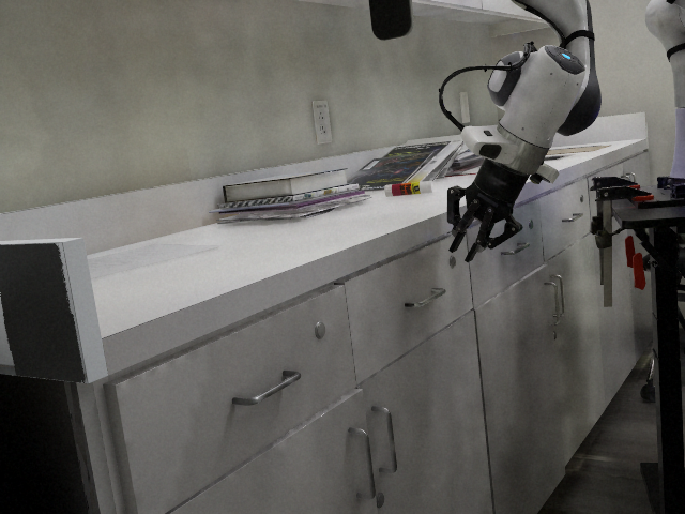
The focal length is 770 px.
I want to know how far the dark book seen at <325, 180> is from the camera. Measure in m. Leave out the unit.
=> 1.77
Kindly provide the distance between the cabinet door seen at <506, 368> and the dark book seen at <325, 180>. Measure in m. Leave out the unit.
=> 0.58
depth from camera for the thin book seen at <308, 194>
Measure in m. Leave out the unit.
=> 1.67
